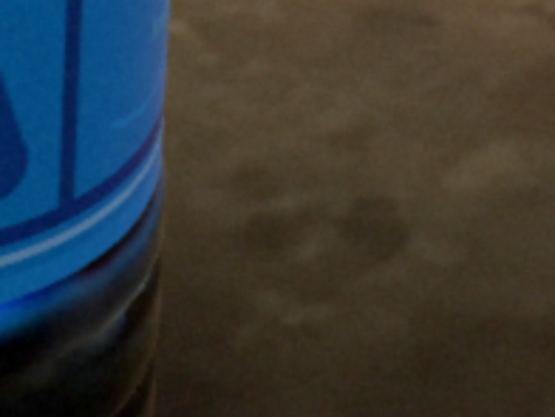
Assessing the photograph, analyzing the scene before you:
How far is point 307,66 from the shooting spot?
46.6cm

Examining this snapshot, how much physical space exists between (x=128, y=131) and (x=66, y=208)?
1.3 cm

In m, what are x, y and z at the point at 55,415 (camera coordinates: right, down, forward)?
(-0.028, 0.026, 0.325)

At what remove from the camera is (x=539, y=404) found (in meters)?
0.393

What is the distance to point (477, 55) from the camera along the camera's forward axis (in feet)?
1.557

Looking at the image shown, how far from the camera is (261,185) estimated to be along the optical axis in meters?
0.434

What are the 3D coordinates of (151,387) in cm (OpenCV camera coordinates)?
(-1.7, 2.4, 35.2)

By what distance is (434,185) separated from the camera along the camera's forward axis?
0.439m

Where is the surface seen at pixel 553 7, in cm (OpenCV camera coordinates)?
(5.1, -3.7, 49.2)

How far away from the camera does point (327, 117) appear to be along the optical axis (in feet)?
1.485

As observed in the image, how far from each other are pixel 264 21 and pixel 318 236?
0.067 metres

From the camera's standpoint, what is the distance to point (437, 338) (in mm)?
404

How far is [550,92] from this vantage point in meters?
0.467

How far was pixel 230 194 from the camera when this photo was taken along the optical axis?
1.413 ft
